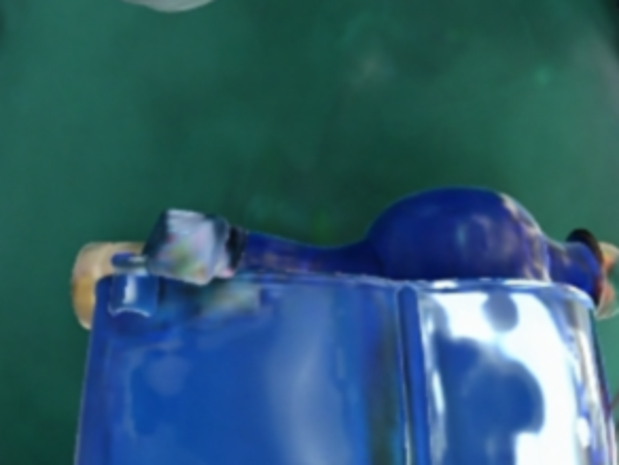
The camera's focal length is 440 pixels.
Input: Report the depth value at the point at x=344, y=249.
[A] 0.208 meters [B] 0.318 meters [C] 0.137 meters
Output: C
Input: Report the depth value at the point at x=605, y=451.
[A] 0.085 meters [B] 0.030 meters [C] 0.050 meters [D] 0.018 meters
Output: A
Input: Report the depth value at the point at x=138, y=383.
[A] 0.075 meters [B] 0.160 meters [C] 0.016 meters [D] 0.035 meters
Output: A
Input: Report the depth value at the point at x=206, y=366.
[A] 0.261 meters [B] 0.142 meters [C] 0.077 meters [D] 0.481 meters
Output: C
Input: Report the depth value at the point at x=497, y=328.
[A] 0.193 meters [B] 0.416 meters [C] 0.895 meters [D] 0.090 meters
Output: D
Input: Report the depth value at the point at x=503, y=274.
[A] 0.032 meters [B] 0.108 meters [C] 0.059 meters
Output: B
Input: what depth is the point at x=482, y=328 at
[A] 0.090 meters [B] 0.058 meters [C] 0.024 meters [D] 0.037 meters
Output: A
